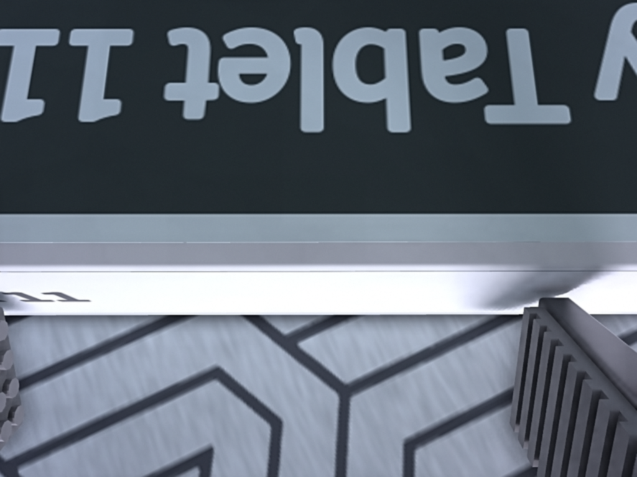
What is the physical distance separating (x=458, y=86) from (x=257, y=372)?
6.5 centimetres

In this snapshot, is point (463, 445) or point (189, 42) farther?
point (463, 445)

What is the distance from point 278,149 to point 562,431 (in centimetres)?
5.4

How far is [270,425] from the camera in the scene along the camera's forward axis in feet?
0.351

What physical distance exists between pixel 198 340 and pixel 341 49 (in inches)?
2.46

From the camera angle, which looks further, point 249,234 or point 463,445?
point 463,445

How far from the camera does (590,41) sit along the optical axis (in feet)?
0.276

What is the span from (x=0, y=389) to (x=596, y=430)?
86 millimetres

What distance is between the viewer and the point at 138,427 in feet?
0.351

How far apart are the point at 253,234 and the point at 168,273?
0.013 meters

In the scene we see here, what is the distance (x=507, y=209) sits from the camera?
0.076 meters

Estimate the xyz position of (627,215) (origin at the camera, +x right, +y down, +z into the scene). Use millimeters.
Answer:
(42, -3, 76)

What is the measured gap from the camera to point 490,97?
0.267 ft

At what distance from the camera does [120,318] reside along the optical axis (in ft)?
0.371

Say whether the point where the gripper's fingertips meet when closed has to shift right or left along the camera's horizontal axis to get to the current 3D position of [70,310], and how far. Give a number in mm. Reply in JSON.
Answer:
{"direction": "left", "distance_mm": 39}

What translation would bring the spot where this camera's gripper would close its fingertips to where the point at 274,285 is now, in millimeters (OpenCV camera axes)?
(2, -10, -19)

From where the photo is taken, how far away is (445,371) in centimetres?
11.0

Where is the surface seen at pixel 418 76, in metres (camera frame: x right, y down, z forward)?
(0.015, -0.024, 0.082)

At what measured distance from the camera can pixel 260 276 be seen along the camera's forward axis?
0.259ft

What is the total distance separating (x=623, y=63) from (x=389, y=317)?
6.0 cm

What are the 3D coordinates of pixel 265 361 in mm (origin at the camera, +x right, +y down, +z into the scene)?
(-11, 24, 111)

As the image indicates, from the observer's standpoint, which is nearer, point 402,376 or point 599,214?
point 599,214

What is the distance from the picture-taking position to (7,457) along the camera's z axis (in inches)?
4.16

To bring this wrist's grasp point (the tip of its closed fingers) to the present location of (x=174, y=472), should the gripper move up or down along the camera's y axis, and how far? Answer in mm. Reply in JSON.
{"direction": "down", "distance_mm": 27}

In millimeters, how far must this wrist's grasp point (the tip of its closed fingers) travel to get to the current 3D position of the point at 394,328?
25
